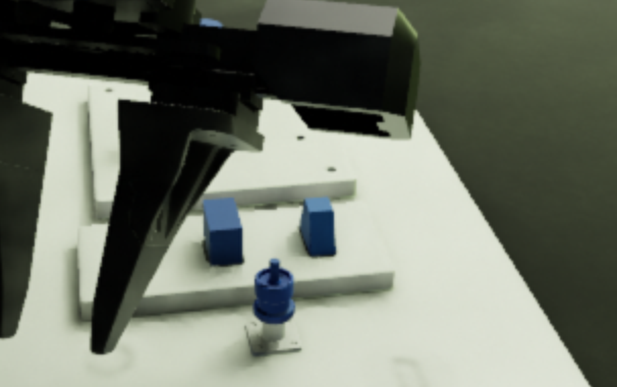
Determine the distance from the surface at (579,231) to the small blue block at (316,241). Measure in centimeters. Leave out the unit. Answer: 12.2
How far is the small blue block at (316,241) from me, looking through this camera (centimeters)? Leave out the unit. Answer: 37.9
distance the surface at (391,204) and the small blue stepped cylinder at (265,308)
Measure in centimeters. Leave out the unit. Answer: 10.8
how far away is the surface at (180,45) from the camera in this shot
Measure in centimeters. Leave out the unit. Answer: 26.9
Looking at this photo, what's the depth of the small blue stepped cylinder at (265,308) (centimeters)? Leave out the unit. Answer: 34.0
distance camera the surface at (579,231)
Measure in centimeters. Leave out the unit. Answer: 42.9
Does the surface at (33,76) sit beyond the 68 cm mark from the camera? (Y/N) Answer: N.
